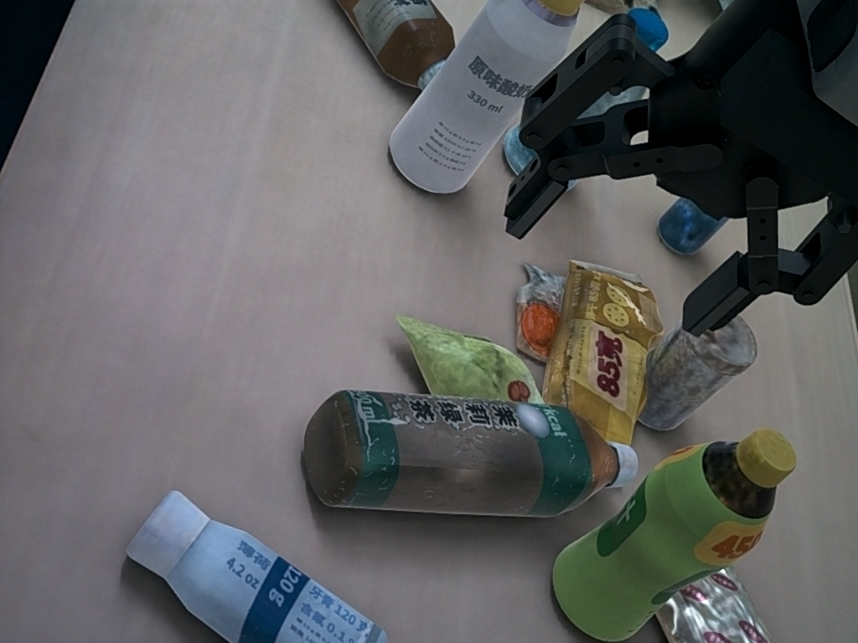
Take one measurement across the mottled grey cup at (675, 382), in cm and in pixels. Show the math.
Actual size ≈ 5.2 cm
Opposite edges: (646, 355), (700, 405)
Size in pixels = √((700 - 646)² + (405 - 355)²) = 74 px
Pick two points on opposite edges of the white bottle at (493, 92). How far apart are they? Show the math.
Actual size ≈ 6.3 cm
Opposite edges: (447, 59), (519, 111)
Size in pixels = √((519 - 447)² + (111 - 59)²) = 89 px
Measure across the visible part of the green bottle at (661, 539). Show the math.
Actual size ≈ 6.0 cm
Opposite edges: (628, 499), (697, 581)
Size in pixels = √((697 - 628)² + (581 - 499)²) = 107 px
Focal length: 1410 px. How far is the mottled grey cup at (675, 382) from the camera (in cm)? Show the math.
Distance from the camera = focal length × actual size / size in pixels = 1410 × 5.2 / 74 = 99.1 cm
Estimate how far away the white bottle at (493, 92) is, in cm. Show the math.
Distance from the camera = focal length × actual size / size in pixels = 1410 × 6.3 / 89 = 99.8 cm
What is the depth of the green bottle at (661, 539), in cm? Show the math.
Distance from the camera = focal length × actual size / size in pixels = 1410 × 6.0 / 107 = 79.1 cm
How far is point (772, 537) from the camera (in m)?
1.01
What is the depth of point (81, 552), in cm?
73.7
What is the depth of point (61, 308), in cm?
82.4
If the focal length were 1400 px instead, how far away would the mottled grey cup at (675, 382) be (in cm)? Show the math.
Distance from the camera = focal length × actual size / size in pixels = 1400 × 5.2 / 74 = 98.4 cm
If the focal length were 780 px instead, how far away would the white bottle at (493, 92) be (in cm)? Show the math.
Distance from the camera = focal length × actual size / size in pixels = 780 × 6.3 / 89 = 55.2 cm
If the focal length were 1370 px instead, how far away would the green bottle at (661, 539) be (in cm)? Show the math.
Distance from the camera = focal length × actual size / size in pixels = 1370 × 6.0 / 107 = 76.8 cm
